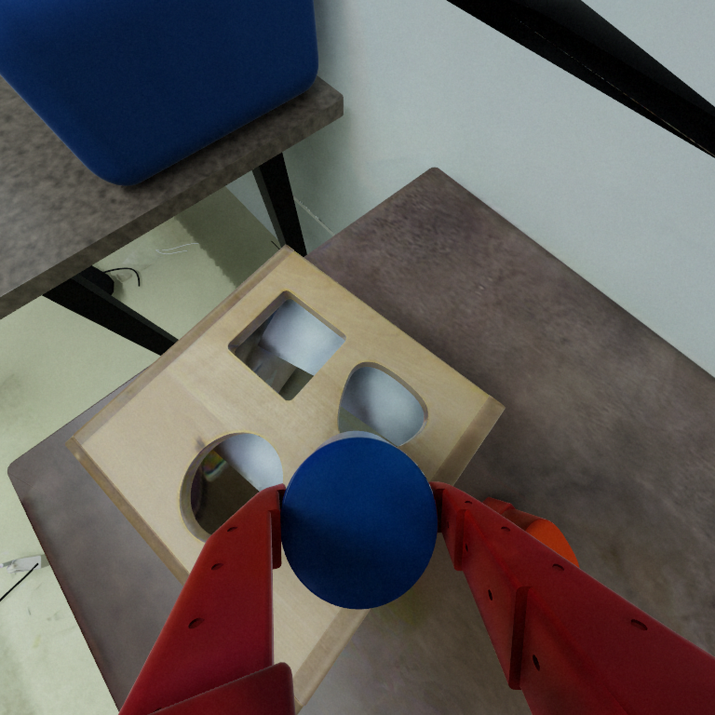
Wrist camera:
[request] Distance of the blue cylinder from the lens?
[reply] 6.6 centimeters
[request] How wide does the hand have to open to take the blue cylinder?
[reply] 3.6 centimeters
